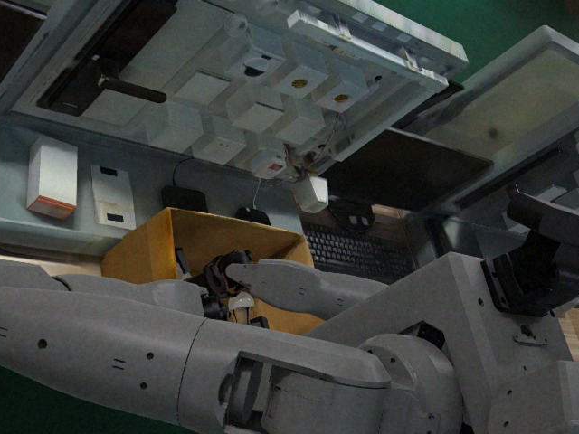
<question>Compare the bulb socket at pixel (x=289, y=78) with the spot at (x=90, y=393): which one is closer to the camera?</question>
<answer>spot at (x=90, y=393)</answer>
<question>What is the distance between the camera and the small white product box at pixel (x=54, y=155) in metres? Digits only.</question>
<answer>1.61</answer>
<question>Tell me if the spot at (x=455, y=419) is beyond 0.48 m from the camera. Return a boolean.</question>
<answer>true</answer>
